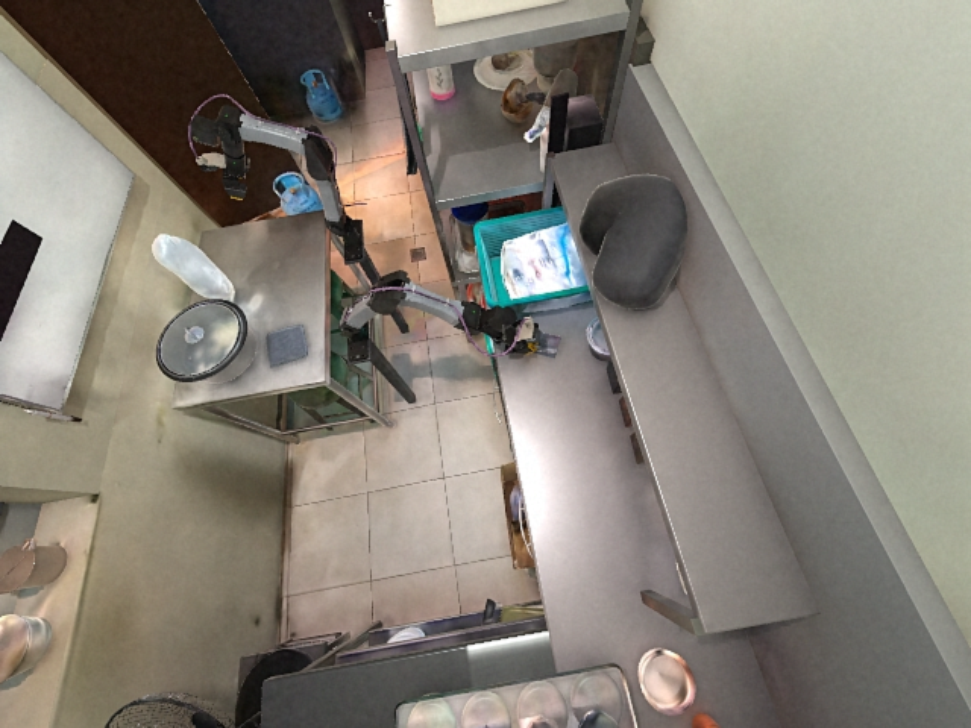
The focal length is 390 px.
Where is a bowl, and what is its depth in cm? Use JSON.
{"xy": [674, 684], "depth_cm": 91.9}
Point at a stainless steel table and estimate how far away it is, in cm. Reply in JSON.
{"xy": [267, 258], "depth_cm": 160.5}
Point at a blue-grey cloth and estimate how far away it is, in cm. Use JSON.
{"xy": [281, 343], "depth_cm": 143.3}
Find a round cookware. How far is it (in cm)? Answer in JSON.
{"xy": [196, 331], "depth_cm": 130.2}
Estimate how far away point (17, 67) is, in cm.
107.9
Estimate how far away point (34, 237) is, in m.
1.04
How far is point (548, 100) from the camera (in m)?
1.22
